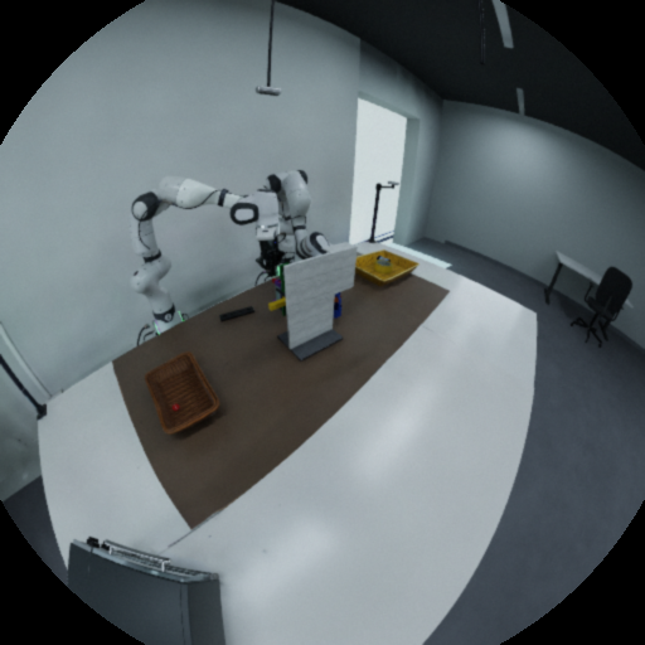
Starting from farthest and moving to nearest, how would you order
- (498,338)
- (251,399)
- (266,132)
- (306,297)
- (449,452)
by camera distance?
(266,132), (498,338), (306,297), (251,399), (449,452)

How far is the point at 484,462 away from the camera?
1.847 ft

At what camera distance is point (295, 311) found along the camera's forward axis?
83.5 centimetres

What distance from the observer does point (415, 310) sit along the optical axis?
116.6cm

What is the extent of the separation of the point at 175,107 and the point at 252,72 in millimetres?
603

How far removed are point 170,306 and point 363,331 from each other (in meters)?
0.909

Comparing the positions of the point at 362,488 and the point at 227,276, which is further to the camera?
the point at 227,276

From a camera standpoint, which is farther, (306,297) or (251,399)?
(306,297)

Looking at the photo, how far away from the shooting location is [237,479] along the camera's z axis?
0.542 meters

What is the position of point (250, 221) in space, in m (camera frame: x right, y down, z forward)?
(-0.260, -0.364, 0.835)

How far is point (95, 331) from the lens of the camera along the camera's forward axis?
1.145 meters

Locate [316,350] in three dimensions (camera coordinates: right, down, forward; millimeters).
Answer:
(-21, 103, 915)

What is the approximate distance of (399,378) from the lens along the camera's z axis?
837 millimetres

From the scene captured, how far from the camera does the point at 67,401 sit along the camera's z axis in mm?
616

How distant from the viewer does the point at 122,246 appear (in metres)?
1.109

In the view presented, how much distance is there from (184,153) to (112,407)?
139.8 cm

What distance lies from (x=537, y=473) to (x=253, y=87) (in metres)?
3.236
